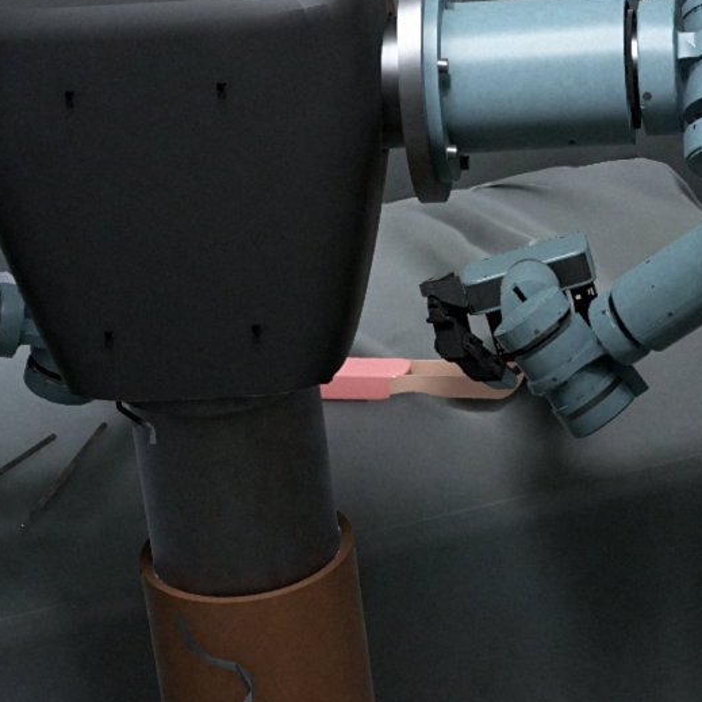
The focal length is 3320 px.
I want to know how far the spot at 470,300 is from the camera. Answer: 2.73 metres
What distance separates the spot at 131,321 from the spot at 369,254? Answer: 0.17 metres
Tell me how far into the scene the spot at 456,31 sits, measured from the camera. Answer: 2.20 metres
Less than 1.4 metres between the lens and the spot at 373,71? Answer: No
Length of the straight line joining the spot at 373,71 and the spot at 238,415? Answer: 0.28 metres
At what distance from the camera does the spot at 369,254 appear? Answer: 2.28 metres
